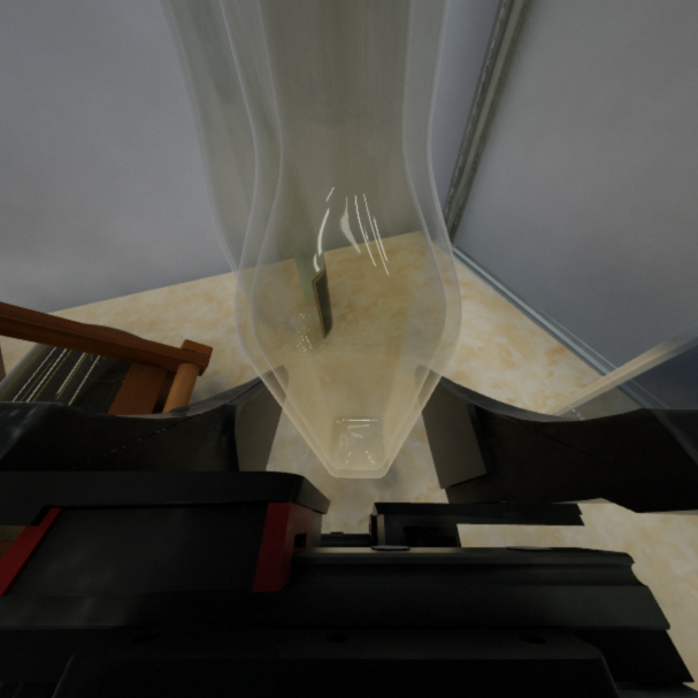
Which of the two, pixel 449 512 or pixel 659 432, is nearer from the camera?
pixel 659 432

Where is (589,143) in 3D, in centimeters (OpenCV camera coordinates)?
(29.7, -25.1, 27.5)

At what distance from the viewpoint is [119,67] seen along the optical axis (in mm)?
231

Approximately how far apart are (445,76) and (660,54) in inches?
8.38

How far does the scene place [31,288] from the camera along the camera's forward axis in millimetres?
324

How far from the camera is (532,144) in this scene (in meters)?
0.328

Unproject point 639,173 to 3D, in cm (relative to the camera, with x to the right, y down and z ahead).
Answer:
(32.3, -19.2, 24.4)

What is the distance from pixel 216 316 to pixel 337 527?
304 mm

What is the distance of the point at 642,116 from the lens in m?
0.233

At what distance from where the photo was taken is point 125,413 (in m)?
0.142

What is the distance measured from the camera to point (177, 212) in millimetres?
323

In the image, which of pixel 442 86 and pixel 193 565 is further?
pixel 442 86

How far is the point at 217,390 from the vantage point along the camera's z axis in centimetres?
25.5

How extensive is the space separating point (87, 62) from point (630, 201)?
0.579 metres

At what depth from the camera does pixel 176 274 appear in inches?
14.90

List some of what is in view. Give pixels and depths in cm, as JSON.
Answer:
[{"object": "clear glass bottle", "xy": [337, 244], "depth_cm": 3.7}]

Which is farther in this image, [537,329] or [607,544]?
[537,329]

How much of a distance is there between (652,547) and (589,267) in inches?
12.64
